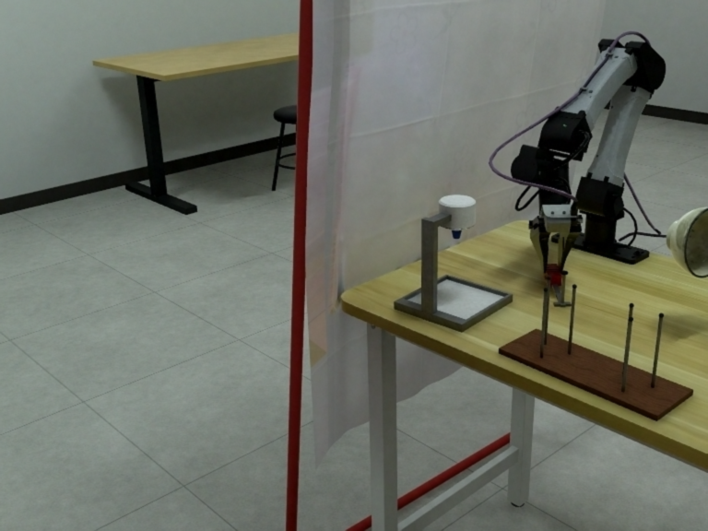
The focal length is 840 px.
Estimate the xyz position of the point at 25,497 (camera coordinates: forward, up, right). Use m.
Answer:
(2.241, -0.615, -0.872)

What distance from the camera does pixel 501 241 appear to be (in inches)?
71.90

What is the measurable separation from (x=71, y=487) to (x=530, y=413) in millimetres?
1235

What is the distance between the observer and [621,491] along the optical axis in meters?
2.192

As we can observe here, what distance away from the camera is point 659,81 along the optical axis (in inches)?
65.84

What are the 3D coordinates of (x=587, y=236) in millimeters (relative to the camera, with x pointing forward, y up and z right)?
(1752, 60, 485)

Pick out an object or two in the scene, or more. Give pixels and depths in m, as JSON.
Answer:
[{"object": "grey framed stand", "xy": [465, 307], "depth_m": 1.507}, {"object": "rack", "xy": [581, 370], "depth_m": 1.286}]

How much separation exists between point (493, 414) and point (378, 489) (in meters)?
0.902

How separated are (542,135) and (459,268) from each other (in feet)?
1.010

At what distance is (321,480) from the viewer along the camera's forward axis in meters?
2.271

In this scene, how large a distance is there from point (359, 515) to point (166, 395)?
2.847 feet

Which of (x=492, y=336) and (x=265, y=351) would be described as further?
(x=265, y=351)

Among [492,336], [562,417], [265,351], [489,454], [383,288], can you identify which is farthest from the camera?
[265,351]

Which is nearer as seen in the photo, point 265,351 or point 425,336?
point 425,336

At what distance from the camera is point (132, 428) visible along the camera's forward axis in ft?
8.314

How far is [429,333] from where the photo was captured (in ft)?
4.713

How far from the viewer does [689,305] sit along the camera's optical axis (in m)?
1.508

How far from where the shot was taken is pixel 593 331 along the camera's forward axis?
142.6 centimetres
